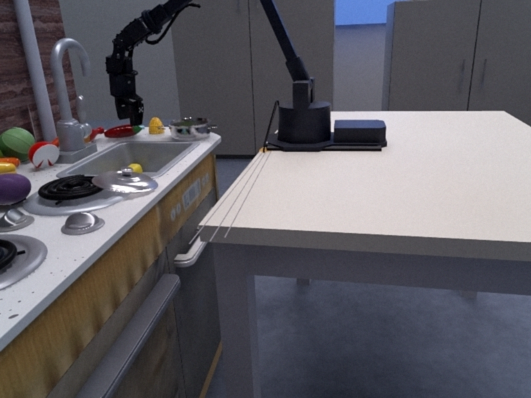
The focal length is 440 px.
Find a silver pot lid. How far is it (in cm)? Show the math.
Location: (131, 184)
Opposite edges: (92, 179), (154, 179)
Size in the image = 154 − 92 = 62 px
Actual size ≈ 9.1 cm
Distance = focal length × actual size / size in the image = 440 × 9.1 / 62 = 64.6 cm
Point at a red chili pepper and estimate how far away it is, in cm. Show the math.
Location: (121, 133)
Opposite edges: (104, 134), (142, 128)
Size in the image = √((142 − 104)² + (134 − 128)²) = 38 px
Actual size ≈ 8.7 cm
Distance = focal length × actual size / size in the image = 440 × 8.7 / 38 = 100.7 cm
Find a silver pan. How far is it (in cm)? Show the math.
Location: (193, 130)
Opposite edges: (158, 128), (210, 128)
Size in the image = 210 − 158 = 52 px
Actual size ≈ 12.2 cm
Distance = focal length × actual size / size in the image = 440 × 12.2 / 52 = 103.2 cm
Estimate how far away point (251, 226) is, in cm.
50.3
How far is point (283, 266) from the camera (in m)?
0.528
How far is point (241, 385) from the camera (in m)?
0.604
